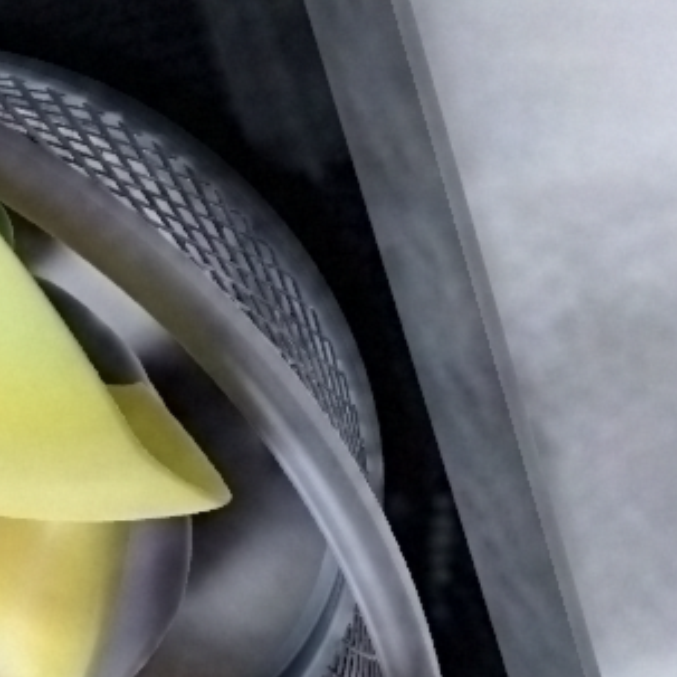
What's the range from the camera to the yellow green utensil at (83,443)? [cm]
7.6 cm
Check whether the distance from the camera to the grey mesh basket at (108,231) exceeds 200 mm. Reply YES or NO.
NO
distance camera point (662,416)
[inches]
6.1 in
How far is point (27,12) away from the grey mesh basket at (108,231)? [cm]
5.7 cm
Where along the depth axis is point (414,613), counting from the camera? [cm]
10.4 cm
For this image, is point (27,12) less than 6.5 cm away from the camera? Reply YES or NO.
NO
